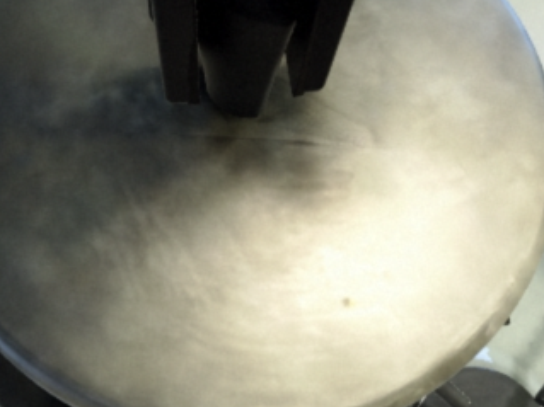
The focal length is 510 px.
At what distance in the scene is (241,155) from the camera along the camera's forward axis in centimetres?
12.1

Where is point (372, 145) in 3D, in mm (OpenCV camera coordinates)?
(22, -11, 127)

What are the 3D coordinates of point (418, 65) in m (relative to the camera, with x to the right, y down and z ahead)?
(0.034, -0.031, 0.139)

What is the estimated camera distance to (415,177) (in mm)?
125

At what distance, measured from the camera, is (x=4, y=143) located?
0.385 feet

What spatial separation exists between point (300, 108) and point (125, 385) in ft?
0.25

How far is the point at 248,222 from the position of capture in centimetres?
11.5

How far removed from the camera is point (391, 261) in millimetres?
116

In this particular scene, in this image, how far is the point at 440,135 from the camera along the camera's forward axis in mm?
131

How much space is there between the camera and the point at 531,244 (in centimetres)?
12.5

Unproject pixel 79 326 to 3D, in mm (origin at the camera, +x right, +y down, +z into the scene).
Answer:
(-42, 27, 102)

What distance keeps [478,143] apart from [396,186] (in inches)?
0.95

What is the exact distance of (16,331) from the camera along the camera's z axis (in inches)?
3.96

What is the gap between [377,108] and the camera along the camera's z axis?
13.1cm
